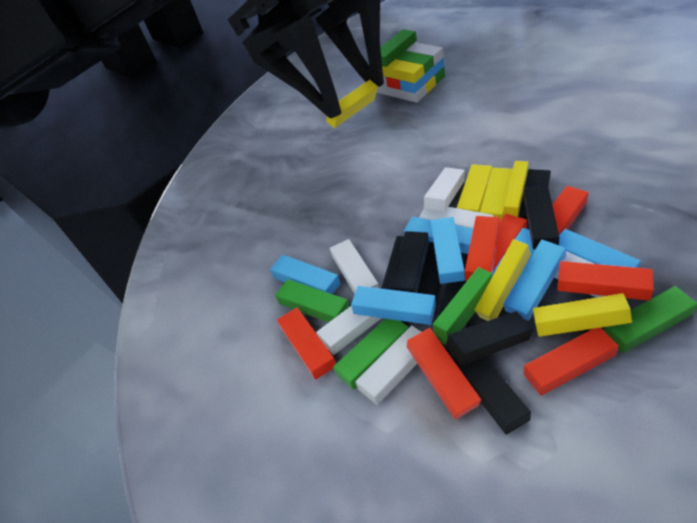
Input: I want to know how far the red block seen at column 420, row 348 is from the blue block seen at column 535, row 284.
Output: ~84 millimeters
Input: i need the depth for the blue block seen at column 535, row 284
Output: ~340 millimeters
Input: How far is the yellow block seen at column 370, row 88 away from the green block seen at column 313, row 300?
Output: ~194 millimeters
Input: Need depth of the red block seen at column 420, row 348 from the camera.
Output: ~321 millimeters
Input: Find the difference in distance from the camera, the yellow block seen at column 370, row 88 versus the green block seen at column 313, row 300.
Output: ~83 millimeters
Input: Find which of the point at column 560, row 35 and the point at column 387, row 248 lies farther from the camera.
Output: the point at column 560, row 35
